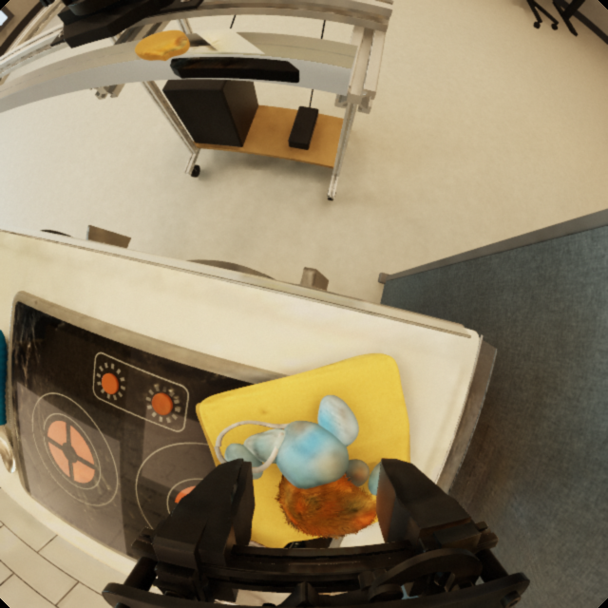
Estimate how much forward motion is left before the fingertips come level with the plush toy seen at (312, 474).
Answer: 12 mm
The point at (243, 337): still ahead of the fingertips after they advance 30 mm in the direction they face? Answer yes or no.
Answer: yes
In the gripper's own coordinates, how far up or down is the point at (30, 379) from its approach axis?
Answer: 14 mm up
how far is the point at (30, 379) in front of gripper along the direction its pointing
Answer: 46 mm
